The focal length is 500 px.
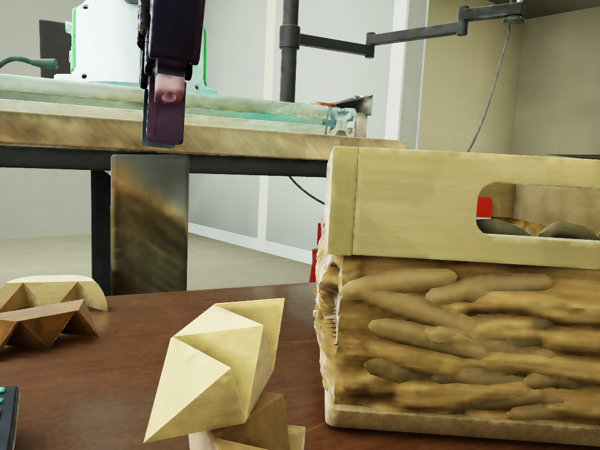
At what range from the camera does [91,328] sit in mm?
310

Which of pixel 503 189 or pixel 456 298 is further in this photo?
pixel 503 189

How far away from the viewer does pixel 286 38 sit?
3.282 feet

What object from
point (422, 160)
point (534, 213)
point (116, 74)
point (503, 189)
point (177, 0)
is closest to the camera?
point (422, 160)

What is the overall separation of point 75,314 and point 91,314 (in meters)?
0.061

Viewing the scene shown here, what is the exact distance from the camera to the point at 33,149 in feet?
1.535

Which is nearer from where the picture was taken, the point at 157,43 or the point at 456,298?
the point at 456,298

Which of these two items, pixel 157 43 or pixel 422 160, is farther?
pixel 157 43

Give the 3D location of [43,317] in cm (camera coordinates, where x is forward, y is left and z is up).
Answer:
(28.6, 14.6, -5.3)

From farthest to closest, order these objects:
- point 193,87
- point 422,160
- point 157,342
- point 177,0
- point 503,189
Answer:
point 193,87
point 503,189
point 157,342
point 177,0
point 422,160

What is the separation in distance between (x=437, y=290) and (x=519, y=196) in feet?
1.012

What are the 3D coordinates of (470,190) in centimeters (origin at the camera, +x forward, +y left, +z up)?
(19.8, -6.7, 1.4)

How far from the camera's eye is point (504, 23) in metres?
0.914

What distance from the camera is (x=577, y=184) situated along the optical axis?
0.197 metres

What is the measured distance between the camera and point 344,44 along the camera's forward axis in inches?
41.96

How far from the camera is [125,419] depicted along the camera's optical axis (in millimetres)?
216

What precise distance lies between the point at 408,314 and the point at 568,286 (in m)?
0.065

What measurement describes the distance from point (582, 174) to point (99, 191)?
1476 mm

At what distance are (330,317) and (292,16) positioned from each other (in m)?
0.897

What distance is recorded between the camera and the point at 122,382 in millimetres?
252

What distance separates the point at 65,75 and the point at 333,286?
0.478m

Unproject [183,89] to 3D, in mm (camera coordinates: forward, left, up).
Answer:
(290, 67, 78)

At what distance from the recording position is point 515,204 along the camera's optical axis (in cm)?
47.9
